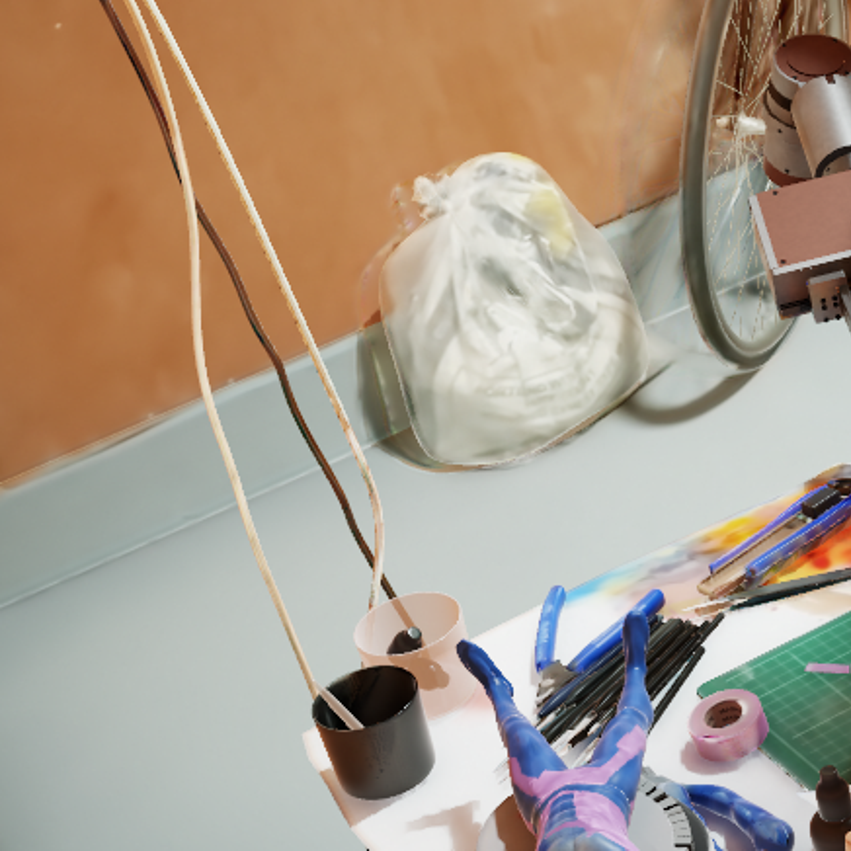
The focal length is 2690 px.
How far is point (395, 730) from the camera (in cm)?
159.7
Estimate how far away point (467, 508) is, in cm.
333.6
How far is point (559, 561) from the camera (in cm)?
317.9
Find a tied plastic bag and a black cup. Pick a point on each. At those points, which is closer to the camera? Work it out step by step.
Tied plastic bag: pixel (473, 289), depth ≈ 334.7 cm
Black cup: pixel (397, 734), depth ≈ 159.8 cm
Comparison: 159.8 < 334.7
Closer to the camera: black cup
